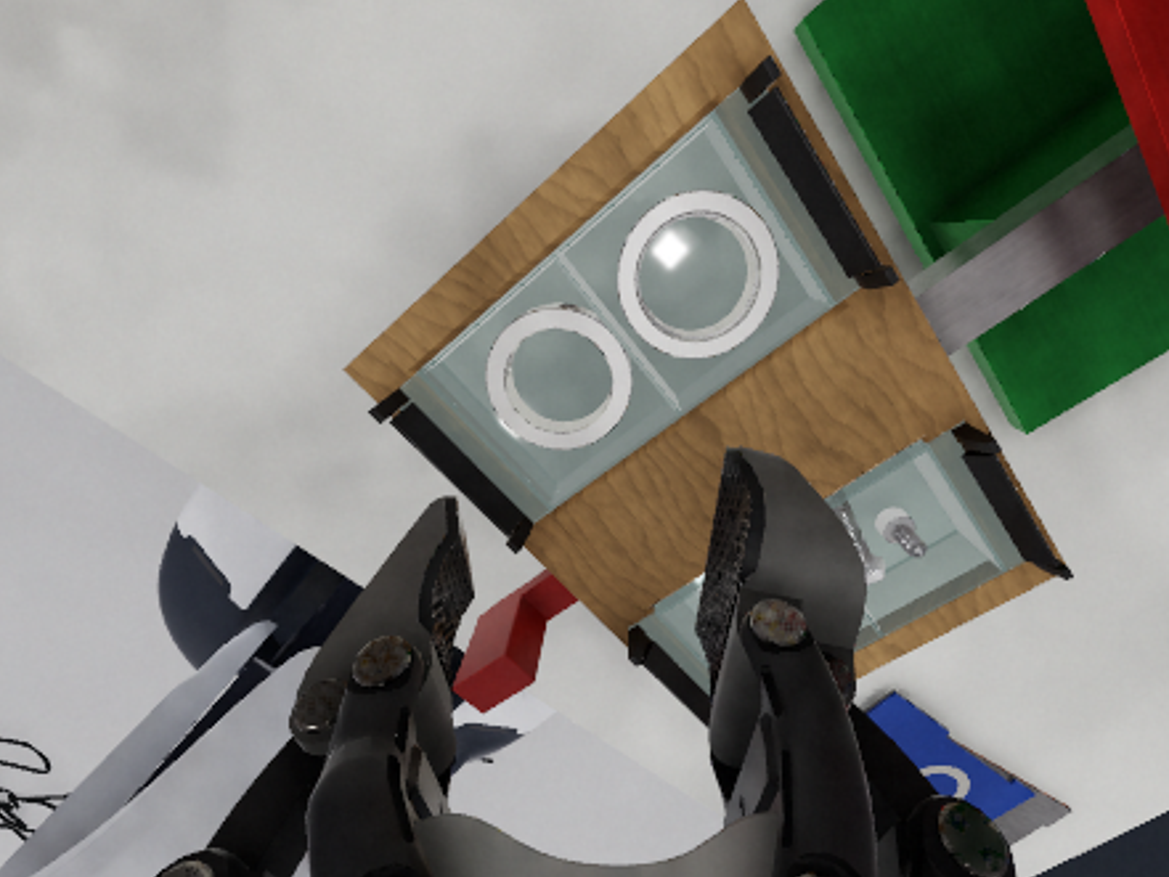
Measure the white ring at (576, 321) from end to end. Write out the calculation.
True size ≈ 4.8 cm
Endpoints: (511, 320), (603, 436)
Size in pixels = sqrt((603 - 511)^2 + (436 - 320)^2) = 148 px
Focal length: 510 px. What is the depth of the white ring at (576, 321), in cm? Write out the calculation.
Distance = focal length * true size / size in pixels = 510 * 4.8 / 148 = 16.5 cm
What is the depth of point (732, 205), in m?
0.15
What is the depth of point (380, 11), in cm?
18.9
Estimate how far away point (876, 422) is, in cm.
16.8
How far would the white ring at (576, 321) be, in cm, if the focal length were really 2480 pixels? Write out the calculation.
Distance = focal length * true size / size in pixels = 2480 * 4.8 / 148 = 80.4 cm
